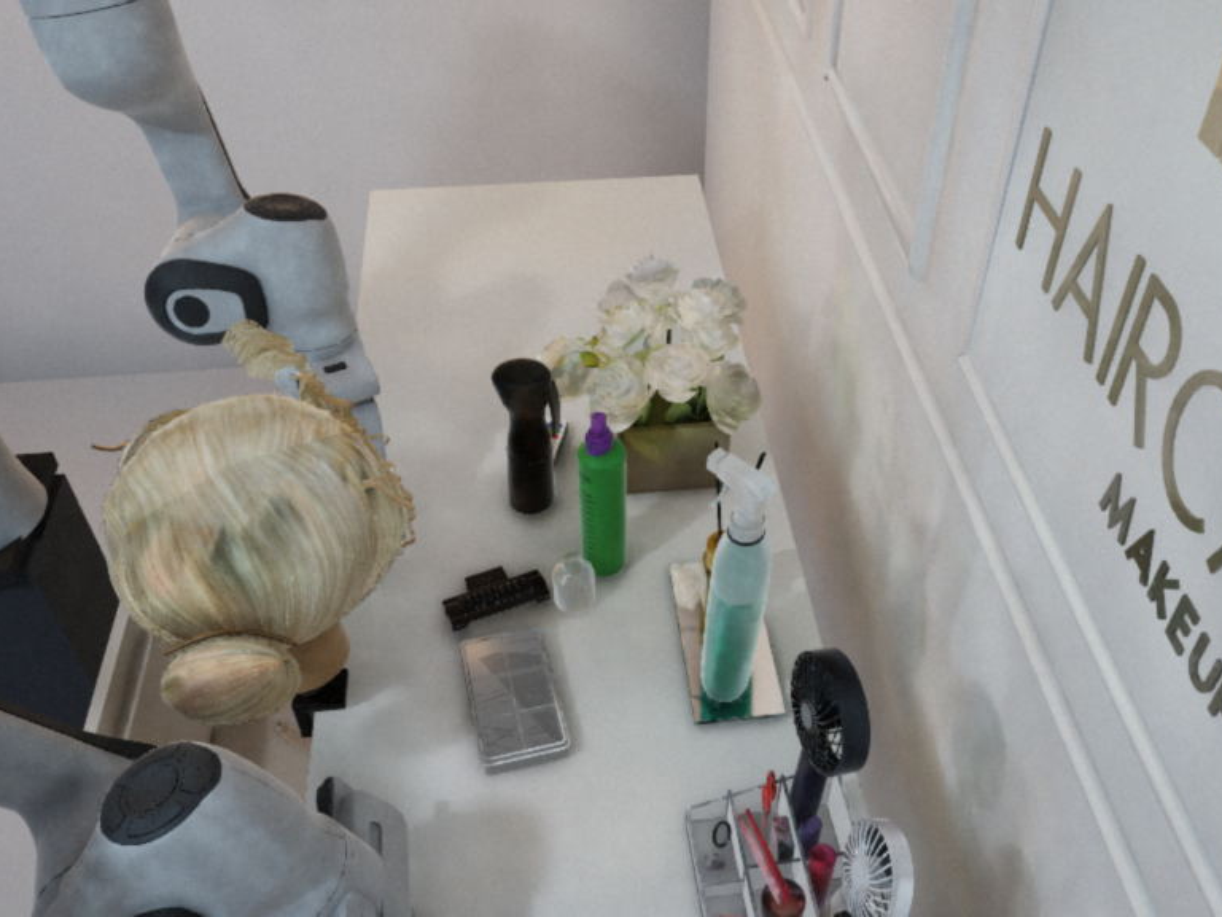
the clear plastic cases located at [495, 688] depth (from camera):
1048 millimeters
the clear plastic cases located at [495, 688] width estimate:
78 millimeters
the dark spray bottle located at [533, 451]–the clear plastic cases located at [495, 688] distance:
246 millimeters
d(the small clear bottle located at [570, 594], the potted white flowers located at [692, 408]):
253 millimeters
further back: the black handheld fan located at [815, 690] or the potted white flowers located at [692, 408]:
the potted white flowers
